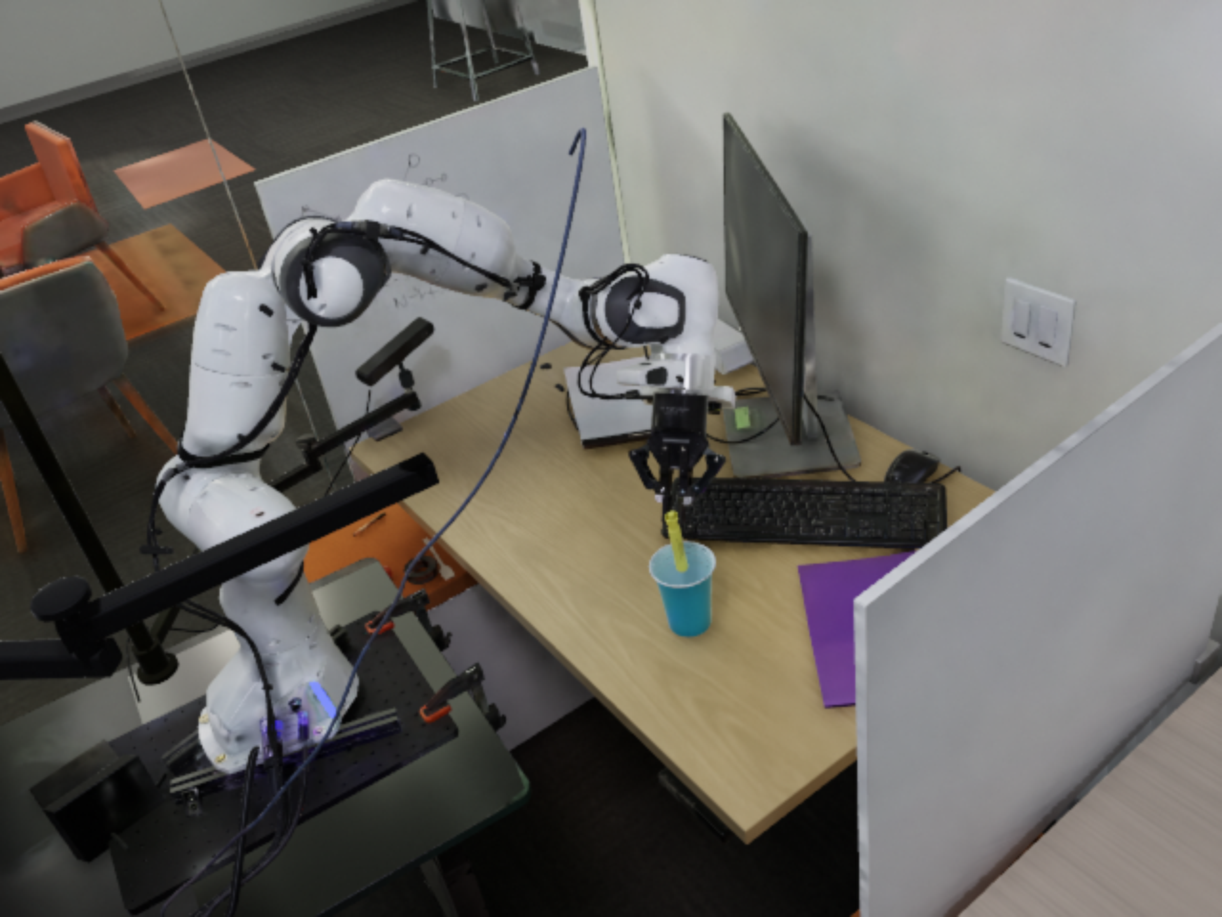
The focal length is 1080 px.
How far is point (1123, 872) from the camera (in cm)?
125.2
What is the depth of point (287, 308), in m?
1.254
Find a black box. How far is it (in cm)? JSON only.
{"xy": [113, 788], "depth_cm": 138.6}
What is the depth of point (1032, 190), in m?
1.529
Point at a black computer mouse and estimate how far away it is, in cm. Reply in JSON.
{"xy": [907, 470], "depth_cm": 177.6}
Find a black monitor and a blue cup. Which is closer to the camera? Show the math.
Black monitor: at (768, 304), depth ≈ 169.2 cm
Blue cup: at (688, 600), depth ≈ 153.2 cm
Comparison: 153.2 < 169.2
Closer to the camera: blue cup
